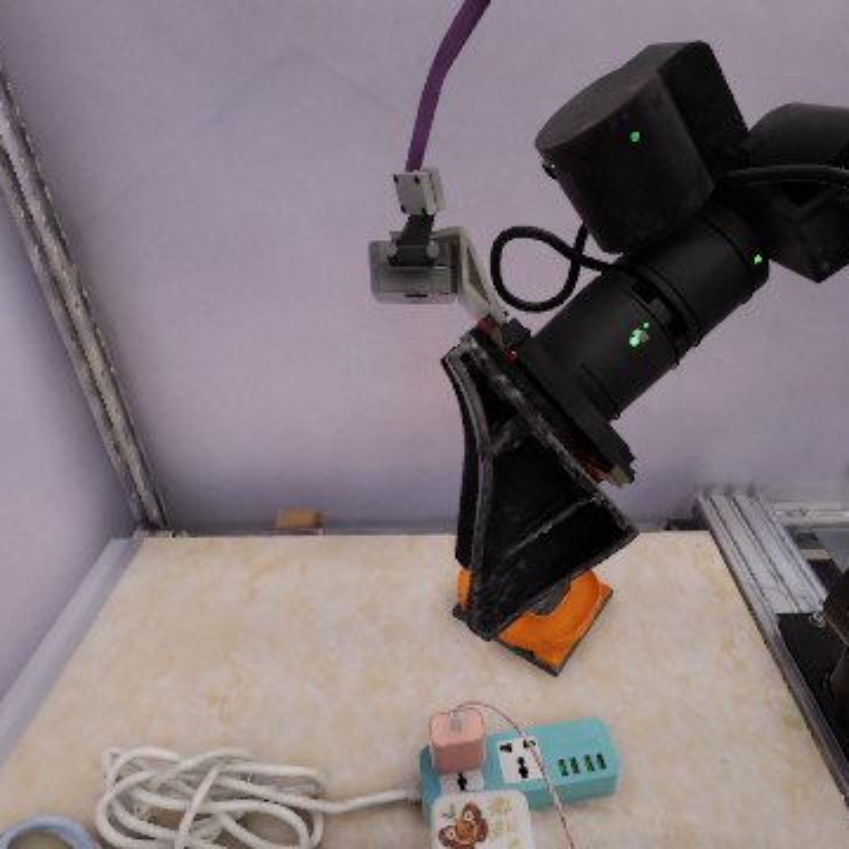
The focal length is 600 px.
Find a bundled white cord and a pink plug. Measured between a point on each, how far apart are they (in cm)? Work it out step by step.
Bundled white cord: pixel (119, 812), depth ≈ 43.4 cm
Pink plug: pixel (461, 739), depth ≈ 45.9 cm
Difference in the image plane ≈ 25.0 cm
Depth difference = 45.9 - 43.4 = 2.5 cm
Straight-line distance = √(difference in the image plane² + depth difference²) = √(25.0² + 2.5²) = 25.1 cm
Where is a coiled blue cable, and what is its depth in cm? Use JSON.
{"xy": [81, 838], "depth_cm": 44.9}
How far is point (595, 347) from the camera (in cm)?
26.6
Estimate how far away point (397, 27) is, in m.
0.52
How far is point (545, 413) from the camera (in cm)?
22.4
